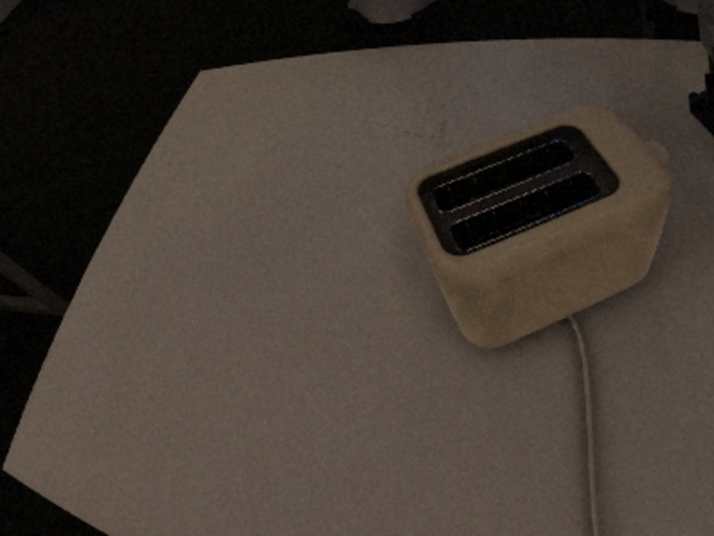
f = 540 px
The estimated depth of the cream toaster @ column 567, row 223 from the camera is 392 mm.
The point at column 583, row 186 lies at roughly 438 mm from the camera.
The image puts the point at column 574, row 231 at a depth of 390 mm.
